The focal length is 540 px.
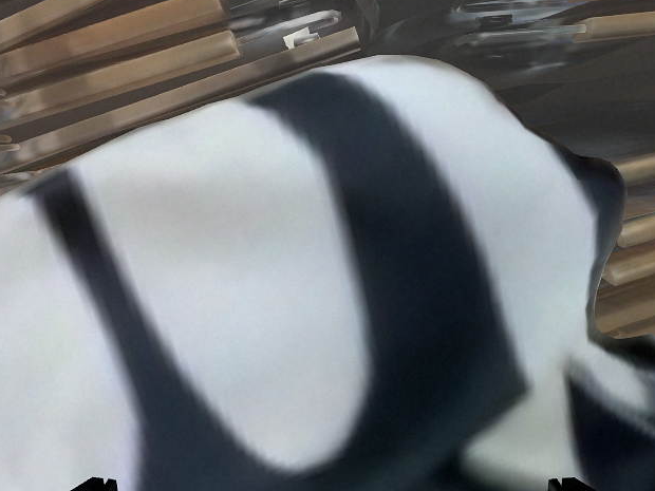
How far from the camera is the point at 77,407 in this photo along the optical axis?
0.415 ft

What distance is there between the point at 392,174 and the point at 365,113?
0.55 inches

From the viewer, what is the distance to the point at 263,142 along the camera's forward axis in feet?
0.37

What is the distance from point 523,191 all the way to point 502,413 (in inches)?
2.04

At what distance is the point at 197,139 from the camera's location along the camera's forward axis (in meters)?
0.12

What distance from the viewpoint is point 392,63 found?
122mm

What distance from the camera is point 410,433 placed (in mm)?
125

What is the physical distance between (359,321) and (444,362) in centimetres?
2.2

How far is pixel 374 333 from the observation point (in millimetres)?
118

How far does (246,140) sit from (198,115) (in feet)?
0.07

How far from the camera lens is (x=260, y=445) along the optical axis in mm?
126

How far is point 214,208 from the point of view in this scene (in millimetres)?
113

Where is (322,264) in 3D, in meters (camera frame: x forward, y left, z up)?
(0.114, 0.001, -0.004)

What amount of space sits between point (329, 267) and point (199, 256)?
28 millimetres

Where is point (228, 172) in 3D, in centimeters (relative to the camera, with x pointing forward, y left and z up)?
(11.3, 2.1, 1.5)

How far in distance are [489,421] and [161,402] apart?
76mm

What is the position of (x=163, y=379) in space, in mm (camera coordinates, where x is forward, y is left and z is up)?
(122, 37, -30)

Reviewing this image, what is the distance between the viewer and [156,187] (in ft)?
0.38
